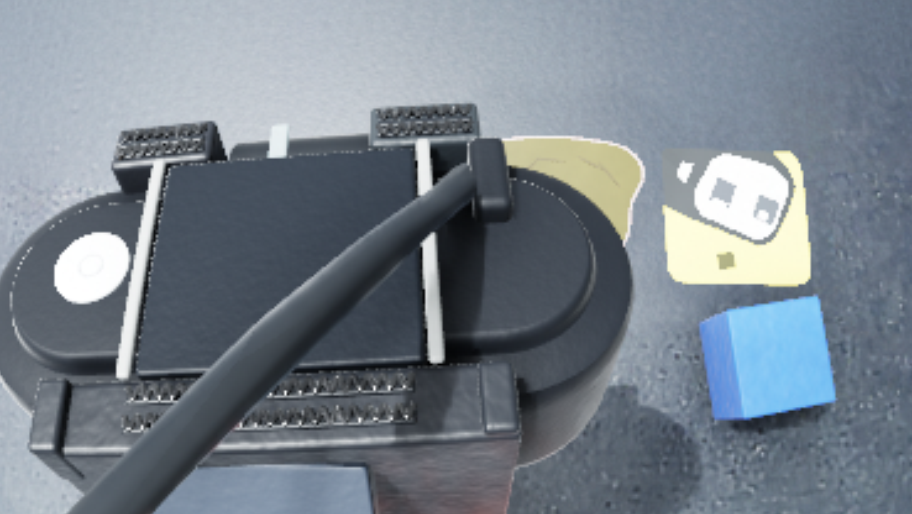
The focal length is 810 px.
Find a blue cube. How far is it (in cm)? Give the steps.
Pixel: (777, 379)
Edges: (757, 306), (775, 412)
Span in pixels = sqrt((775 - 757)^2 + (412 - 306)^2) = 108 px
Physical span ≈ 2.9 cm
Distance from the camera = focal length * physical span / span in pixels = 810 * 2.9 / 108 = 21.8 cm
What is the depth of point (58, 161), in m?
0.252
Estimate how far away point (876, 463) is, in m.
0.229
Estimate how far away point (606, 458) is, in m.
0.232
